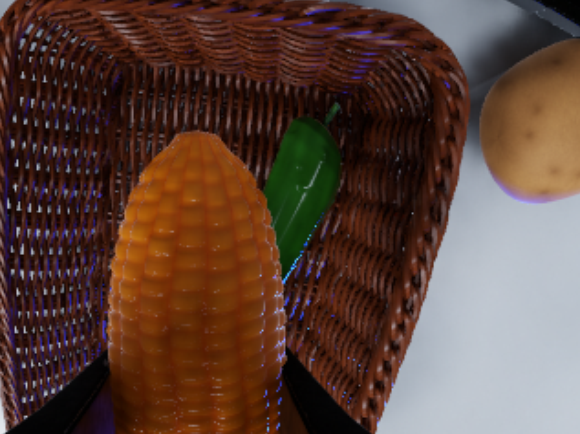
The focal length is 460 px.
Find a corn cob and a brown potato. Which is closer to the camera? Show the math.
Corn cob: at (176, 422), depth ≈ 10.6 cm
Brown potato: at (571, 125), depth ≈ 14.4 cm
Compare the depths: 10.6 < 14.4
Closer to the camera: corn cob
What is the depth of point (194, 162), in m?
0.103
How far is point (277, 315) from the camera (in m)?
0.113
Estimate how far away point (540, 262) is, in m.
0.223
